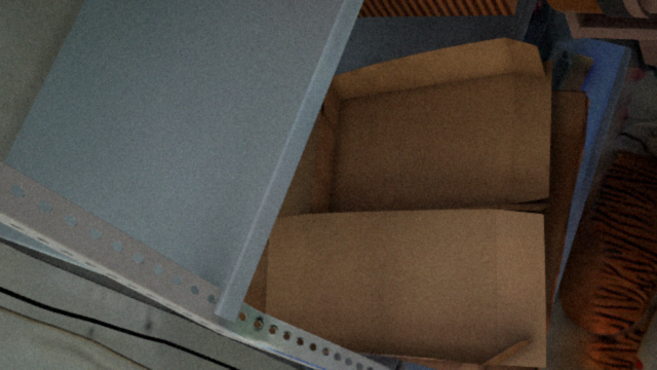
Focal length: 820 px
[request] Can you tell how far the spot at pixel (364,290) is from the camera, in centimetres? Answer in JSON.
[reply] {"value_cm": 104.7}
[request] How far into the scene is the open brown cardboard box at (461,148), counting from the camera, in centimetres? Answer in JSON.
[reply] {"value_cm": 108.1}
[request] distance camera the spot at pixel (162,15)
[centimetres] Answer in JSON.
[reply] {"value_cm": 95.4}
[request] What is the distance between the open brown cardboard box at (461,148) and the spot at pixel (162,15), measured point to point, in centimetres? Answer in JSON.
[reply] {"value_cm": 41.6}
[request] how much deeper in the frame is the spot at pixel (645,337) than the spot at pixel (502,144)
[centimetres] Answer in JSON.
[reply] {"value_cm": 47.9}
[request] Depth of the spot at pixel (275,76) from the viewer, in centimetres? Answer in JSON.
[reply] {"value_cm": 82.7}
[request] I want to know how far the spot at pixel (227,215) is from the camera. [centimetres] Answer in JSON.
[reply] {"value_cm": 78.7}
